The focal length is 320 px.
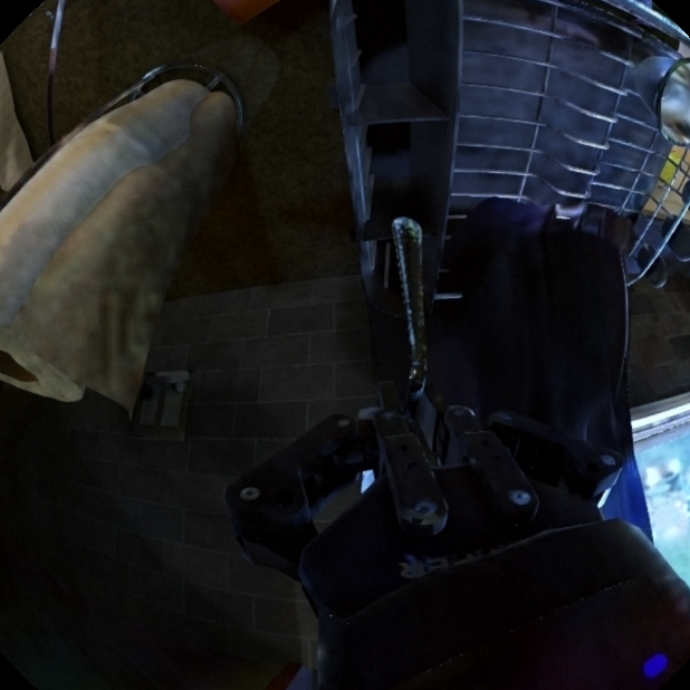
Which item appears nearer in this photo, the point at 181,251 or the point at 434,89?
the point at 434,89

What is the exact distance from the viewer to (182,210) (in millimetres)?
187

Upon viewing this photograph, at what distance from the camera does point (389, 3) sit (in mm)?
128

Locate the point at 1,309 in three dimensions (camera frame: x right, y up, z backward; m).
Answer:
(-0.129, 0.014, -0.069)

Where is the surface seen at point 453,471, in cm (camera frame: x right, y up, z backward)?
(3.4, -3.9, -8.9)

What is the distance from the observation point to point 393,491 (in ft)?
0.254

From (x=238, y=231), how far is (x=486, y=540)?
42.1cm

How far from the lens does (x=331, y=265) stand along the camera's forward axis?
1.490 feet

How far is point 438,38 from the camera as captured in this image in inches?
4.40

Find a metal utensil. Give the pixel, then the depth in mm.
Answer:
(411, 240), 162 mm

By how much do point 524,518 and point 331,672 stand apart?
0.057m

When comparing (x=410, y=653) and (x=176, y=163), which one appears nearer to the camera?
(x=410, y=653)

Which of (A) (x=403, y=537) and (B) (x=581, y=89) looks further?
(B) (x=581, y=89)

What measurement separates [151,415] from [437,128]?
481mm

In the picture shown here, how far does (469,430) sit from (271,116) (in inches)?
12.60

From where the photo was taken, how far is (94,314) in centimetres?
10.9

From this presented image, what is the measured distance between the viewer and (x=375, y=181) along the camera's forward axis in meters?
0.270

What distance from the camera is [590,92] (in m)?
0.178
